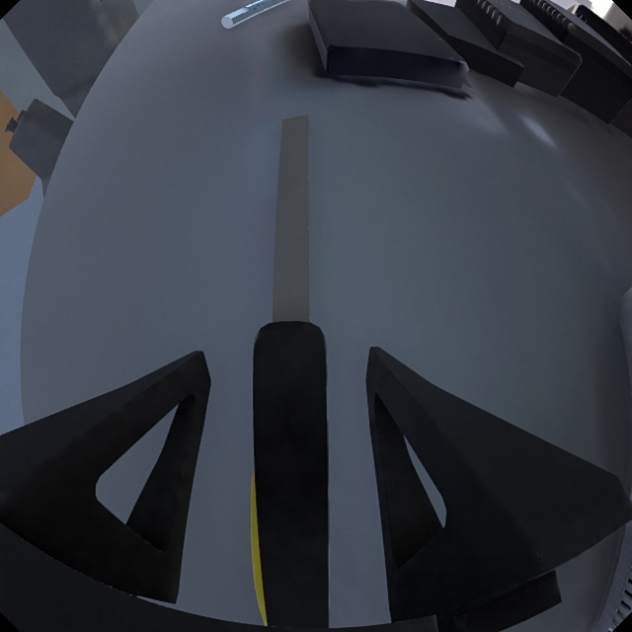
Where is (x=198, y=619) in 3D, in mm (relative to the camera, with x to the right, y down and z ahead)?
(-10, 25, 14)

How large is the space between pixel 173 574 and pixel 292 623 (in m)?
0.054

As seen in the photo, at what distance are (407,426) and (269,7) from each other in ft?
1.179

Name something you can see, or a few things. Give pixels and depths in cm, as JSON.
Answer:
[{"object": "knife", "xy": [289, 379], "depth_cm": 9.0}]

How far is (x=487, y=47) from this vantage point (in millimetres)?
140

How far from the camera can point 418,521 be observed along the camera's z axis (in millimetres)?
60

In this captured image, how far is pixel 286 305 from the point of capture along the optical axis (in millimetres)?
104

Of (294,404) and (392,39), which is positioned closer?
(294,404)

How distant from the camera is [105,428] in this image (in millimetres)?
42

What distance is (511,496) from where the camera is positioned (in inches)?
0.91

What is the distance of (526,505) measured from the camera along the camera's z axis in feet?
0.069

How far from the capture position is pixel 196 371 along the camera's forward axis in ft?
0.279

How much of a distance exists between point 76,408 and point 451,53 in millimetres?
262

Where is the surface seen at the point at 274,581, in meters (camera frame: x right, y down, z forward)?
(-0.014, 0.091, 0.073)

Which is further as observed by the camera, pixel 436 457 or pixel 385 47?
pixel 385 47

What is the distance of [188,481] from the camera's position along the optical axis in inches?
2.88

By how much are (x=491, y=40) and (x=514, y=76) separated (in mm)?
38
